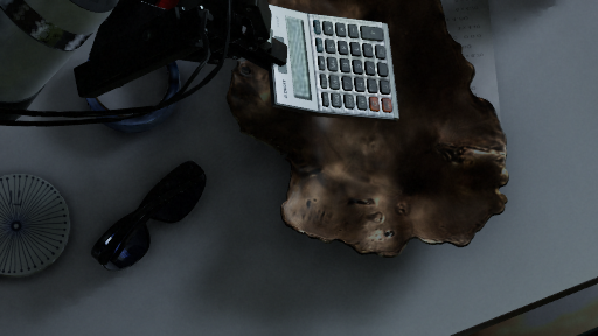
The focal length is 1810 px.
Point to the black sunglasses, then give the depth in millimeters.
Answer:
(110,254), 1698 millimeters

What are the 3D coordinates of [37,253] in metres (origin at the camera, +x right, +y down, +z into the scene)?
(-0.251, 0.083, 1.741)

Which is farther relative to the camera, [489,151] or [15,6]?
[489,151]

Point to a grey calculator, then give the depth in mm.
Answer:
[338, 56], 1699 mm

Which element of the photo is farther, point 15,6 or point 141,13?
point 141,13

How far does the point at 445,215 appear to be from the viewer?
5.653 ft

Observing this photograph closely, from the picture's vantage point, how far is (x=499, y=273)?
5.728ft

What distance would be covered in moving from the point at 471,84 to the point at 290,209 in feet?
0.770

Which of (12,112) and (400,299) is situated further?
(400,299)

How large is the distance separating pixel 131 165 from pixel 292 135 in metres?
0.163

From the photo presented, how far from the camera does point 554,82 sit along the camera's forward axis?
180.2 centimetres

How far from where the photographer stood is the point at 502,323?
2480 mm

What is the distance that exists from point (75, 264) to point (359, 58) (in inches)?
13.32

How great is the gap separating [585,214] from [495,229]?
9.0 cm

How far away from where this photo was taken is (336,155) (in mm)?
1758

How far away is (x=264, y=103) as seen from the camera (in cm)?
176.0

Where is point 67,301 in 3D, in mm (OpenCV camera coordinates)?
(-223, 128, 1736)

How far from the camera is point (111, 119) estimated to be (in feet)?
4.648

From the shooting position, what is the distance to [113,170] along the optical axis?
177.3cm
